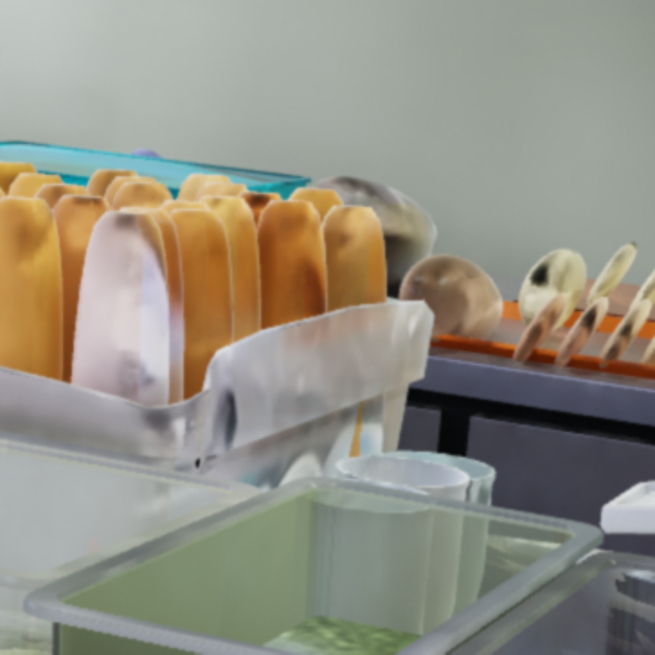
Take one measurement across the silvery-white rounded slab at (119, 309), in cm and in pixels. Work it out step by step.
Actual span ≈ 5.2 cm
Endpoints: (77, 309), (169, 309)
Span in the image = 169 - 77 = 92 px
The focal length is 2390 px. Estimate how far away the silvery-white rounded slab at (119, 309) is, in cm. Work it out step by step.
Distance = focal length * actual span / span in the image = 2390 * 5.2 / 92 = 135.1 cm
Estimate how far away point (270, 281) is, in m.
1.530
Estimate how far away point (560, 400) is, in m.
2.645
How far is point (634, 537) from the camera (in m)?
2.624
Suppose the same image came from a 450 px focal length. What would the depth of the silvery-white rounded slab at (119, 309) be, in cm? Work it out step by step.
Distance = focal length * actual span / span in the image = 450 * 5.2 / 92 = 25.4 cm
